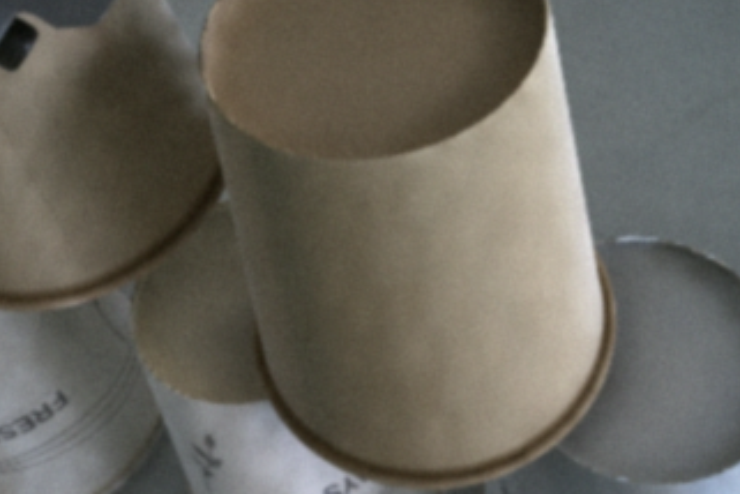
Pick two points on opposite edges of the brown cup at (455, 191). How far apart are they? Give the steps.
Real size ~ 5.4 cm
Endpoints: (237, 235), (578, 167)
Apparent size = sqrt((578 - 237)**2 + (235 - 167)**2) = 348 px
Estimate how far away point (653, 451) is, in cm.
19.0
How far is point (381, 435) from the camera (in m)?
0.182
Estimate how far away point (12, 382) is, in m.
0.250
